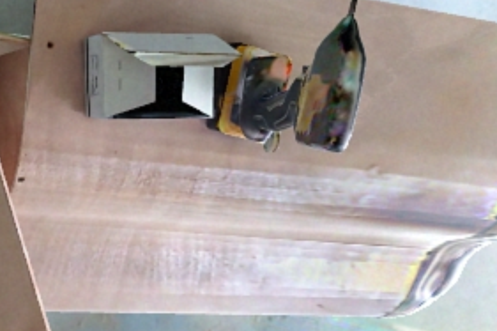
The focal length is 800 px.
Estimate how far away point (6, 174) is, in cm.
102.3
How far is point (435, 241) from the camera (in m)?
1.333
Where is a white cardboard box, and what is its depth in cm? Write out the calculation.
Pixel: (133, 75)
Edge pixels: (84, 75), (214, 75)
Apparent span = 214 - 84 = 130 px
Real span ≈ 14.8 cm
Depth = focal length · real span / apparent span = 800 · 14.8 / 130 = 91.1 cm
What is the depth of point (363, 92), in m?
1.067
